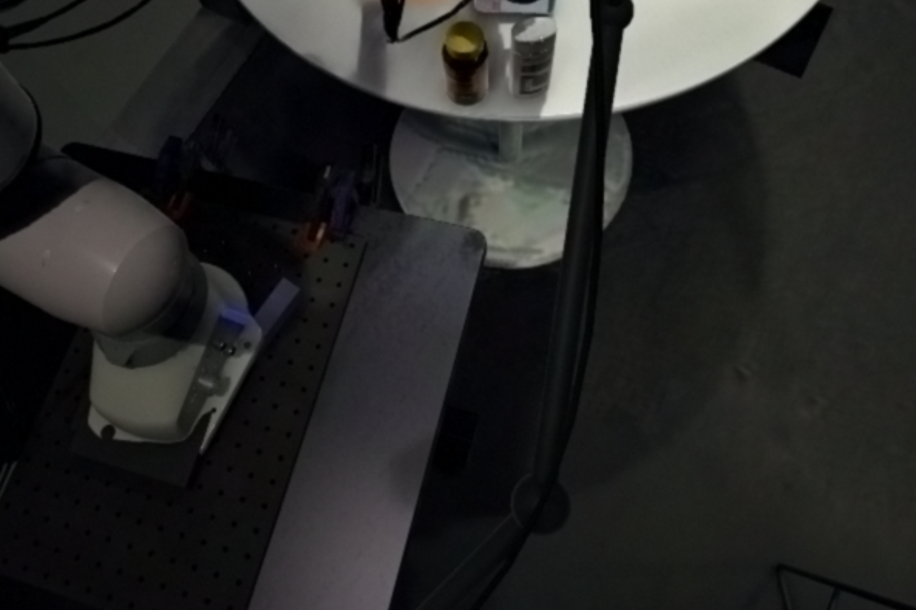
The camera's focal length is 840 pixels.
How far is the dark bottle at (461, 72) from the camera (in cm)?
91.5
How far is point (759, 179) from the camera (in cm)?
201.8
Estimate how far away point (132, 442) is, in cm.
90.7
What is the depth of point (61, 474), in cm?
92.6
